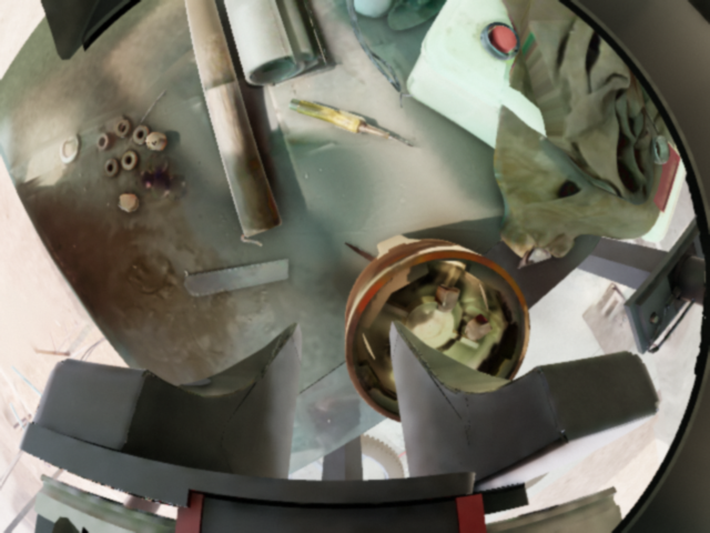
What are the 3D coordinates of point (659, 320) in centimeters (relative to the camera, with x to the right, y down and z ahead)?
(41.7, 7.4, 33.1)

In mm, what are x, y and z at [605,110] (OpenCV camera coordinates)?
(161, -100, 161)

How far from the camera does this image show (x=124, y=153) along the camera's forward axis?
0.29m

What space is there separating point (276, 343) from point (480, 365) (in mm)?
208

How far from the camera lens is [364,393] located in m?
0.23

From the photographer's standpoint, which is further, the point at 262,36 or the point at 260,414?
the point at 262,36

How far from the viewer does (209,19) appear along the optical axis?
24.5 centimetres

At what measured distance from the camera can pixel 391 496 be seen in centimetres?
2.7

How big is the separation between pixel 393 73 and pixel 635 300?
40.0cm

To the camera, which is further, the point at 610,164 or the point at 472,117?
the point at 472,117

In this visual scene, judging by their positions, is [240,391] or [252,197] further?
[252,197]

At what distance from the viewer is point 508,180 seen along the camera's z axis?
0.932 ft

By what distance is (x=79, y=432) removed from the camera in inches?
1.14

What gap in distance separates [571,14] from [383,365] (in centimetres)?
30.4

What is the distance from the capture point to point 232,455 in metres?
0.06

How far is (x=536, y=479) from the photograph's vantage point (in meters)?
1.32

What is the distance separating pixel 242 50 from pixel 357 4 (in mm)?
120
